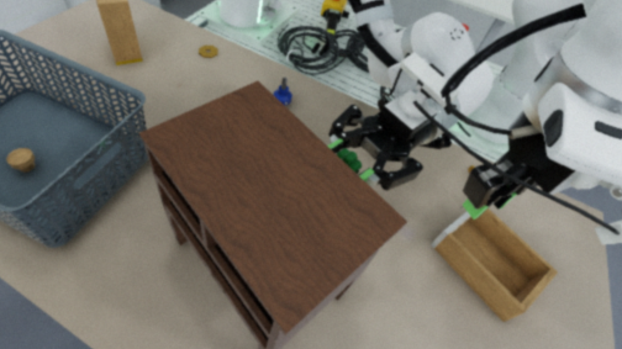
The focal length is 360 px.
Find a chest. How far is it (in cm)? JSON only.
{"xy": [242, 216], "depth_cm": 31.6}
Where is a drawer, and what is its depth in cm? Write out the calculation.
Location: (506, 279)
Edges: (469, 285), (518, 236)
Size in the image = √((518 - 469)² + (285 - 236)²) = 69 px
True size ≈ 10.8 cm
Depth = focal length · true size / size in the image = 360 · 10.8 / 69 = 56.3 cm
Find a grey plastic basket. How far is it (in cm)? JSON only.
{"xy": [57, 137], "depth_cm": 61.3}
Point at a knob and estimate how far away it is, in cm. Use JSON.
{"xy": [22, 154], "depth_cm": 54.7}
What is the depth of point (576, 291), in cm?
56.7
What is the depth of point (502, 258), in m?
0.581
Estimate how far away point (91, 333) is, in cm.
44.4
